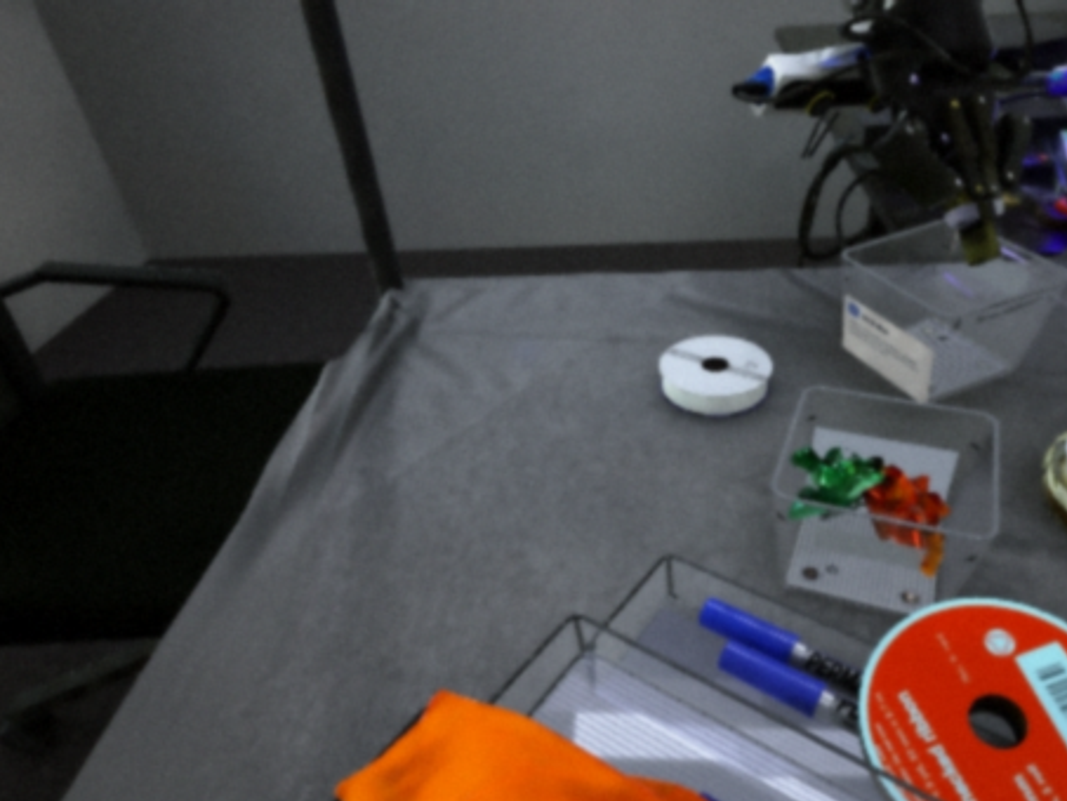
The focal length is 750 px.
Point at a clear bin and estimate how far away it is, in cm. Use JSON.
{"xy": [929, 335], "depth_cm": 45.0}
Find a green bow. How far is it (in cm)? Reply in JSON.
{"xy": [849, 484], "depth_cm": 39.2}
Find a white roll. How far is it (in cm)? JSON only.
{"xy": [684, 368], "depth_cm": 55.6}
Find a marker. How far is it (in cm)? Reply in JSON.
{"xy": [797, 691], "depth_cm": 33.5}
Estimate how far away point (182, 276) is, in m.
1.102
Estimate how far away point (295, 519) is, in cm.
48.4
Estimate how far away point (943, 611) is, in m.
0.312
